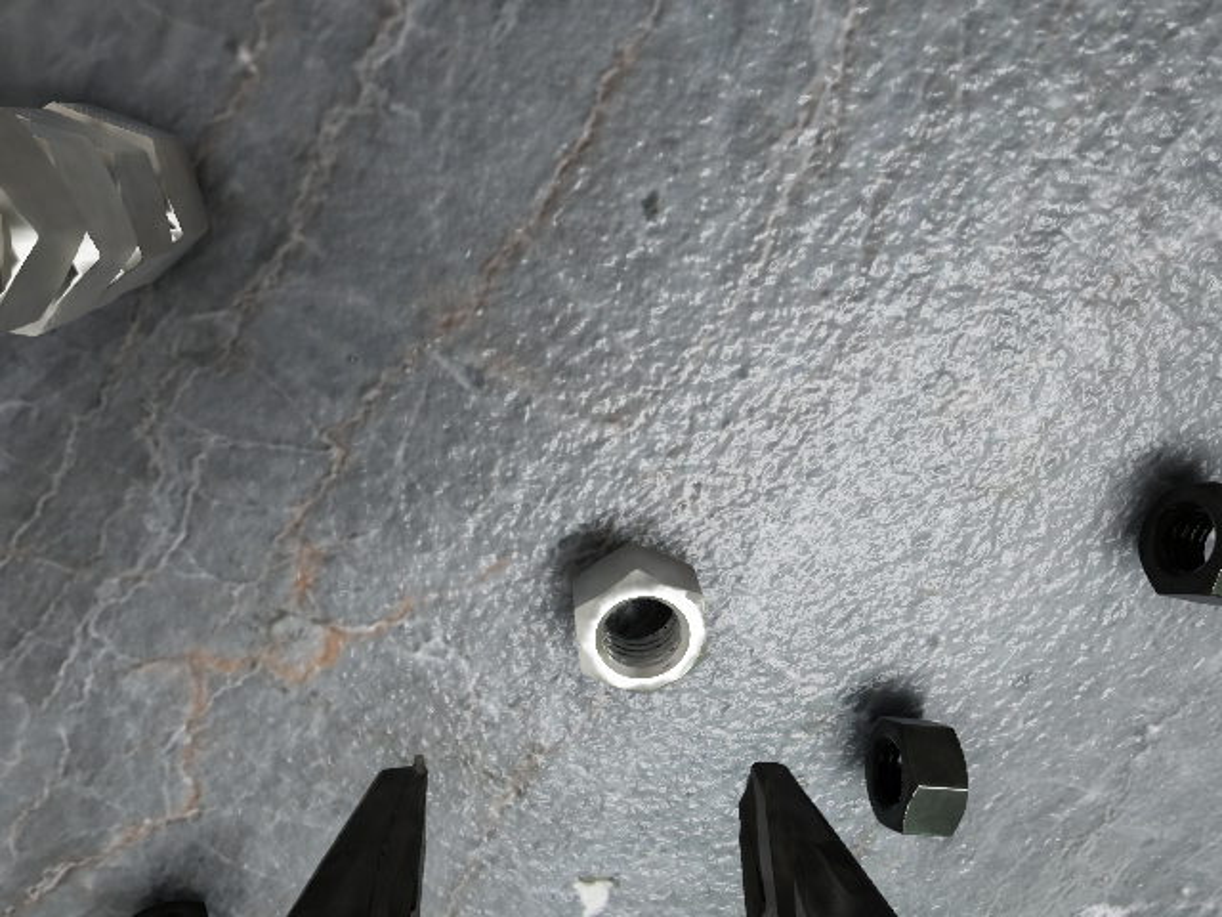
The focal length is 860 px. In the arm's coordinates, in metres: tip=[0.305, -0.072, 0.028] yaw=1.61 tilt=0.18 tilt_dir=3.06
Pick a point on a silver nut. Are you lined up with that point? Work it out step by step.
Silver nut: at (180, 182)
Where the gripper would land: (574, 554)
Offset right in the image ≈ -0.058 m
Offset up in the image ≈ 0.068 m
Image right, in the arm's axes = (cos(yaw), sin(yaw)) = (cos(1.61), sin(1.61)) = (-0.039, 0.999)
Image up, in the arm's axes = (-sin(yaw), cos(yaw)) = (-0.999, -0.039)
Move = offset right * image right + offset up * image up = -0.058 * (-0.039, 0.999) + 0.068 * (-0.999, -0.039) = (-0.066, -0.061) m
Goal = tip + move = (0.305, -0.072) + (-0.066, -0.061) = (0.239, -0.133) m
Distance to move = sqrt((-0.066)^2 + (-0.061)^2) = 0.090 m
Lined up (within 0.02 m)? 0.090 >= 0.02, so no
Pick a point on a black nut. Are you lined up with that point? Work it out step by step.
Black nut: at (923, 803)
Where the gripper would land: (574, 554)
Offset right in the image ≈ 0.064 m
Offset up in the image ≈ -0.045 m
Image right, in the arm's axes = (cos(yaw), sin(yaw)) = (cos(1.61), sin(1.61)) = (-0.039, 0.999)
Image up, in the arm's axes = (-sin(yaw), cos(yaw)) = (-0.999, -0.039)
Move = offset right * image right + offset up * image up = 0.064 * (-0.039, 0.999) + (-0.045) * (-0.999, -0.039) = (0.042, 0.066) m
Goal = tip + move = (0.305, -0.072) + (0.042, 0.066) = (0.347, -0.006) m
Distance to move = sqrt(0.042^2 + 0.066^2) = 0.078 m
Lined up (within 0.02 m)? 0.078 >= 0.02, so no
